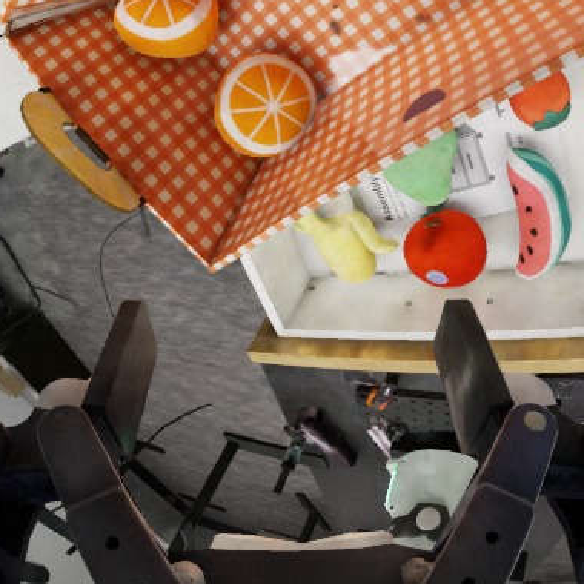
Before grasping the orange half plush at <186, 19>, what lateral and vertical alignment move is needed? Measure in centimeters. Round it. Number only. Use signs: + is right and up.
[-5, 7]

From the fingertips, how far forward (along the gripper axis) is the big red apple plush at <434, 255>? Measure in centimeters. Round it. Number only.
23

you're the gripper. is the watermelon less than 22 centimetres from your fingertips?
no

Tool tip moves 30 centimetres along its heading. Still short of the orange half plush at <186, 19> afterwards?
no

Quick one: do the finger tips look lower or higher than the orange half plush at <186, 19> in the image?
lower

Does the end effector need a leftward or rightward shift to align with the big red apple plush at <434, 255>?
right

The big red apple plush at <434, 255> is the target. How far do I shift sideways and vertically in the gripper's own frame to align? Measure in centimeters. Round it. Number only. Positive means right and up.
[13, -14]

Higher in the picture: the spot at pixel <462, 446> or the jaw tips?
the jaw tips

